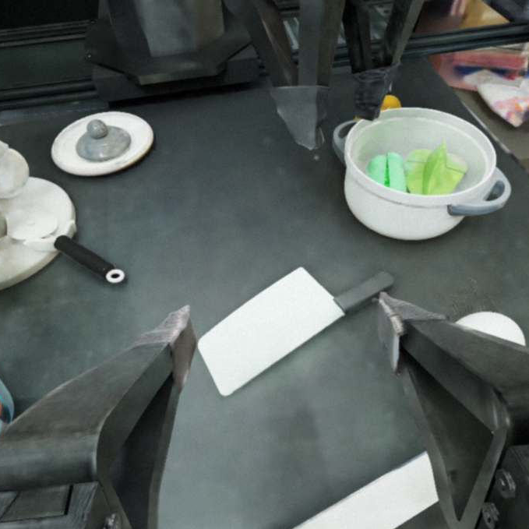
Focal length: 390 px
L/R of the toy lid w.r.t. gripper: Left
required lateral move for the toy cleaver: Right
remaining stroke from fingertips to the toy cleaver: 11.8 cm
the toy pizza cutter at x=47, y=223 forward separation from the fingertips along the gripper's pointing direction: 20.2 cm
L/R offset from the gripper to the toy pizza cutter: Left by 19.0 cm
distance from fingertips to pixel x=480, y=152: 26.6 cm
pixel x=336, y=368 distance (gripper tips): 13.1 cm
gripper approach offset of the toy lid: 31.0 cm
